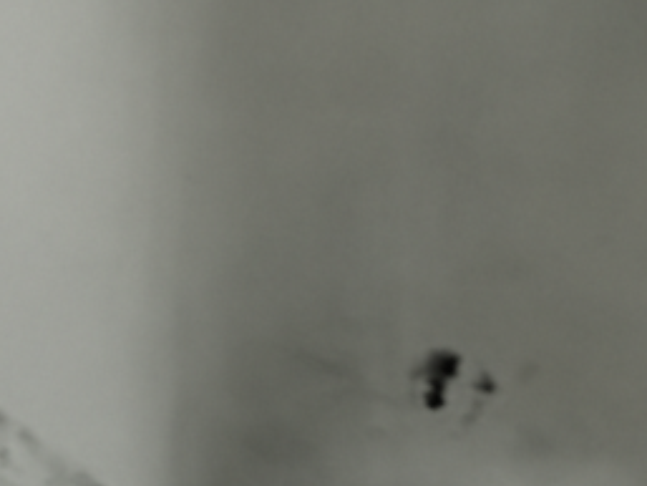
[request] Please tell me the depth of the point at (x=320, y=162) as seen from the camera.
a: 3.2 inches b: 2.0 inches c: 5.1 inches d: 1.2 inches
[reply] c
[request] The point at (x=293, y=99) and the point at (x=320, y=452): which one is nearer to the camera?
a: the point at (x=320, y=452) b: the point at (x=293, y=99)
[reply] b
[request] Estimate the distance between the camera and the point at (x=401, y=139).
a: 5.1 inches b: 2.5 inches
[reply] a
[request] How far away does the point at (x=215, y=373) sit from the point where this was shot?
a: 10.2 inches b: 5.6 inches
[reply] b
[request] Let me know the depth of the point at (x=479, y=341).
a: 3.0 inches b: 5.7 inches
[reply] b
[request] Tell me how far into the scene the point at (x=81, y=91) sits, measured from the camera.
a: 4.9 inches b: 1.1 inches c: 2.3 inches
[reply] a
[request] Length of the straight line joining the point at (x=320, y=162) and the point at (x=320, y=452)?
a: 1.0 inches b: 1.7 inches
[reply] b
